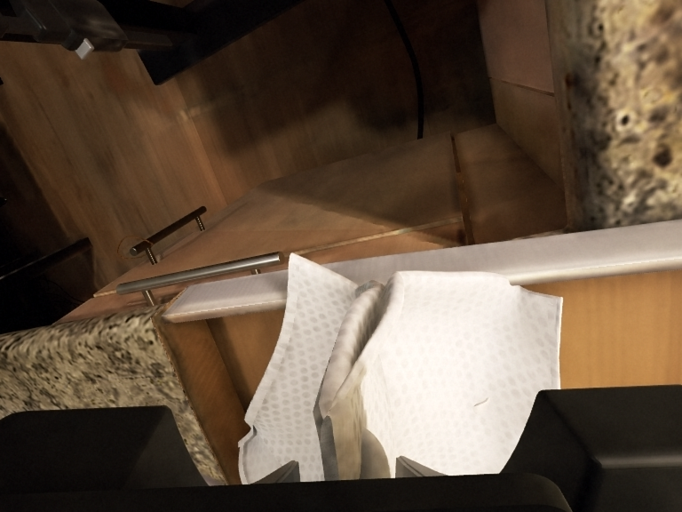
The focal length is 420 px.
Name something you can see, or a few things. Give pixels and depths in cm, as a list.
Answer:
- cabinet door (411, 171): 65.3 cm

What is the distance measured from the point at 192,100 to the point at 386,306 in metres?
1.152

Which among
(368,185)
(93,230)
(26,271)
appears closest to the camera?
(368,185)

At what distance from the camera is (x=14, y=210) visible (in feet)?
4.621

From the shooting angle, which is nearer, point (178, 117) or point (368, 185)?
point (368, 185)

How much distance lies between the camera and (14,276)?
3.766 ft

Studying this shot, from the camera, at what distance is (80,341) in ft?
1.111

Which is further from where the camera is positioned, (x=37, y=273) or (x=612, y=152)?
(x=37, y=273)

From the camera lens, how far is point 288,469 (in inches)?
4.94

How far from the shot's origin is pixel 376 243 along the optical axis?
0.410 metres

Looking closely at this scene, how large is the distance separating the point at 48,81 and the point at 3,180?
411 millimetres

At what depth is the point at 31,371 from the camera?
0.365m

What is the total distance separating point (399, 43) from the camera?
0.961 m

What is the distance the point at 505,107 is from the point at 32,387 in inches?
29.22

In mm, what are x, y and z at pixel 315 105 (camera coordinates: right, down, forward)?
(-64, -382, 1058)

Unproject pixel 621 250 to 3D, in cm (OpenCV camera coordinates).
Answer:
(13.0, -0.3, 19.3)

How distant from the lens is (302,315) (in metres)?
0.227

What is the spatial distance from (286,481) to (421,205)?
1.272 ft
